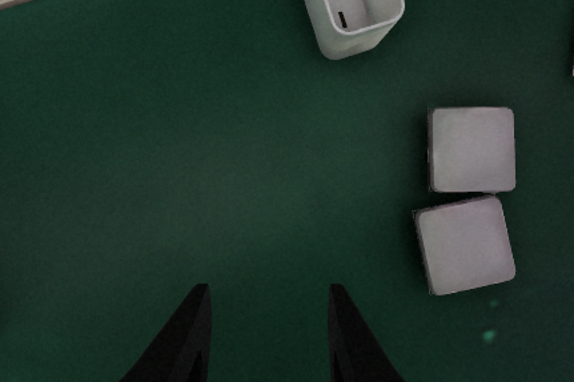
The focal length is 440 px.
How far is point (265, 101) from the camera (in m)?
0.204
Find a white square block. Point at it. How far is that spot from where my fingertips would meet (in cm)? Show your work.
Where the fingertips would meet: at (269, 300), depth ≈ 11.3 cm
White square block: at (465, 241), depth ≈ 18.3 cm
Forward = object depth − fingertip depth = 18.3 − 11.3 = 7.0 cm
Right of the fingertips ≈ 7.9 cm
Down from the fingertips ≈ 0.1 cm
Straight-line distance = √(forward² + right² + down²) = √(7.0² + 7.9² + 0.1²) = 10.6 cm
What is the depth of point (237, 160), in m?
0.203
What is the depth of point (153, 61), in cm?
20.4
